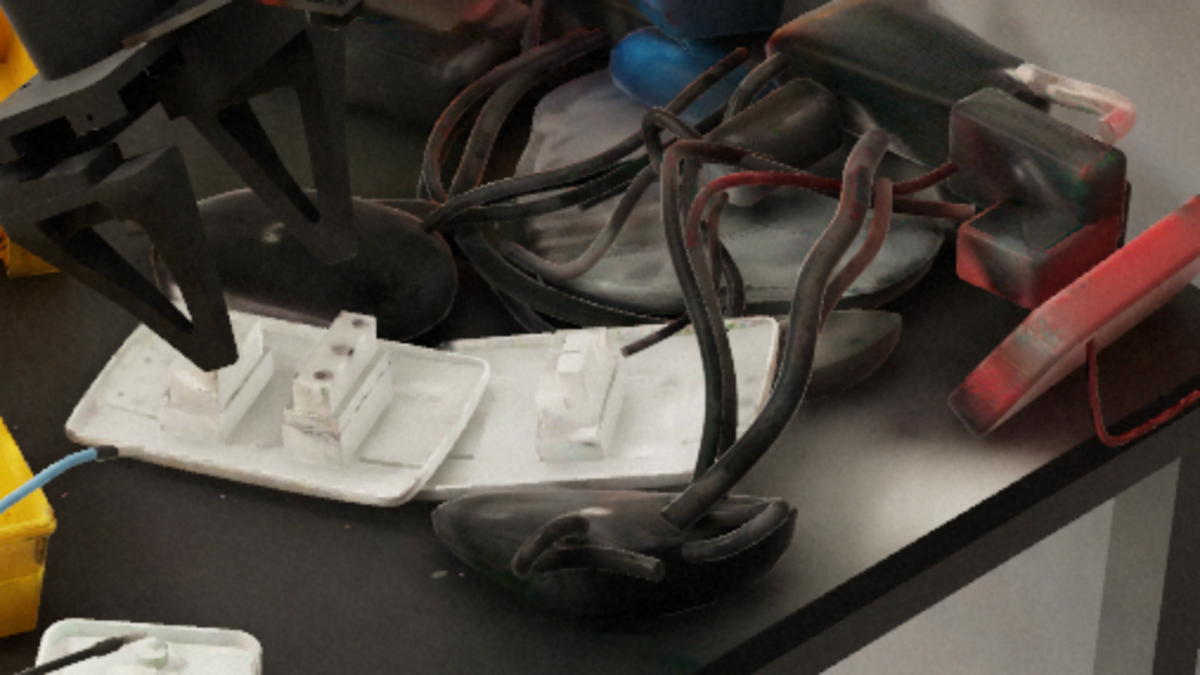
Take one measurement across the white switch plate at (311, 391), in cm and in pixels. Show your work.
Physical span ~ 12.1 cm
Opposite edges: (110, 360), (461, 430)
Apparent span = sqrt((461 - 110)**2 + (430 - 360)**2) = 358 px
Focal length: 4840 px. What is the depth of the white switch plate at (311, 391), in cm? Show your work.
Depth = focal length * physical span / apparent span = 4840 * 12.1 / 358 = 163.6 cm
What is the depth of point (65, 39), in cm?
146.5
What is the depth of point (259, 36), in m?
1.485
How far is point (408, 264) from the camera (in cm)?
158.0
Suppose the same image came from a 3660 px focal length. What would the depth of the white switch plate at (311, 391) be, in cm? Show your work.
Depth = focal length * physical span / apparent span = 3660 * 12.1 / 358 = 123.7 cm
